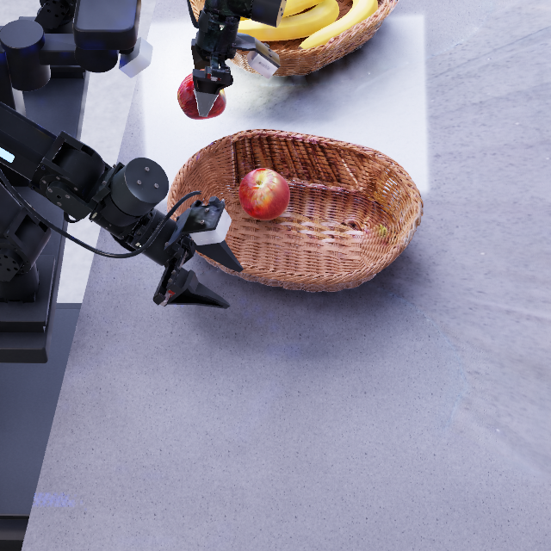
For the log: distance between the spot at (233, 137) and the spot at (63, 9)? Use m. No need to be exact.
~0.3 metres
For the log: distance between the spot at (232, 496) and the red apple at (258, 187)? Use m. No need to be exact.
~0.5 metres
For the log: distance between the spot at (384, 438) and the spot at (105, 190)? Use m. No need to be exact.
~0.5 metres
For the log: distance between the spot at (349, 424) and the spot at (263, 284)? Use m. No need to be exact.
~0.3 metres
